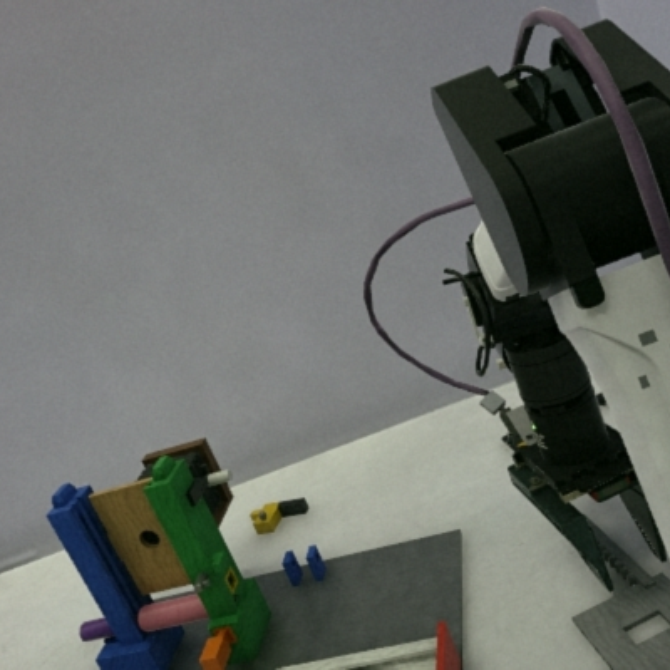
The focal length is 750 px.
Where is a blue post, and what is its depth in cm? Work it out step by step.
Pixel: (89, 548)
Edges: (66, 484), (138, 643)
Size in the image = sqrt((138 - 66)^2 + (643 - 484)^2) = 175 px
Actual size ≈ 16.8 cm
Distance = focal length * actual size / size in the image = 750 * 16.8 / 175 = 72.0 cm
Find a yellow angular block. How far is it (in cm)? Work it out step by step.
Pixel: (277, 510)
Edges: (254, 526), (304, 498)
Size in the image = sqrt((304 - 254)^2 + (526 - 498)^2) = 57 px
Actual size ≈ 6.8 cm
Distance = focal length * actual size / size in the image = 750 * 6.8 / 57 = 89.5 cm
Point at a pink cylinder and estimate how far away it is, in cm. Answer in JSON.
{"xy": [175, 615], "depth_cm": 70.2}
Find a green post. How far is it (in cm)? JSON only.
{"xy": [223, 583], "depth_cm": 68.4}
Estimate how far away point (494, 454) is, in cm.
88.8
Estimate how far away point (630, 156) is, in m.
0.263
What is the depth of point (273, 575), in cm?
80.7
